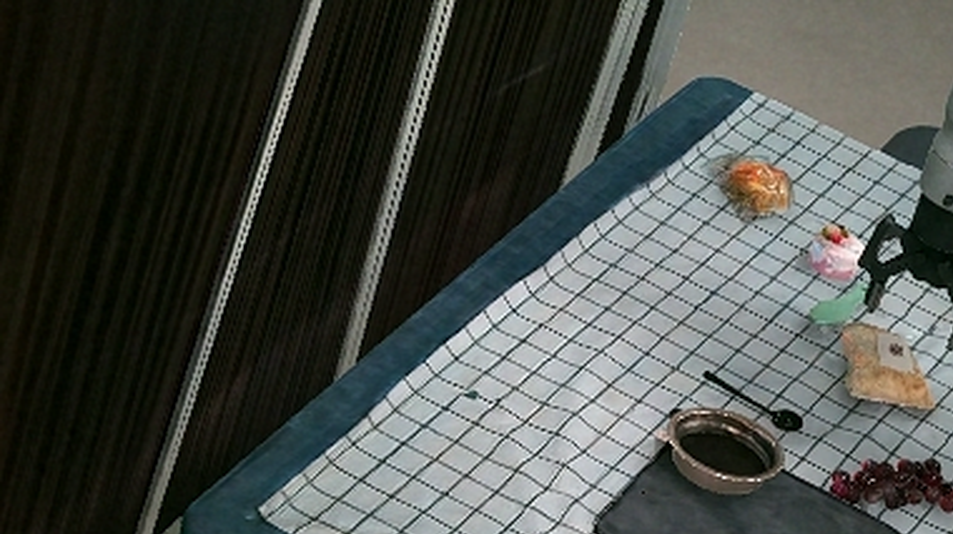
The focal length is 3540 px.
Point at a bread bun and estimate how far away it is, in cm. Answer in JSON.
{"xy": [743, 181], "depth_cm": 438.5}
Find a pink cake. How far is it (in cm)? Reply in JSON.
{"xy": [828, 261], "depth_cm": 430.7}
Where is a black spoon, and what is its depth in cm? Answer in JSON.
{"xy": [791, 424], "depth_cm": 400.6}
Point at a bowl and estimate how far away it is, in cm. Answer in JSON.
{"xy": [751, 452], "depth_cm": 390.4}
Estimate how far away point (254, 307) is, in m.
4.26
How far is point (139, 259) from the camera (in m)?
3.91
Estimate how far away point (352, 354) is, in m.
4.67
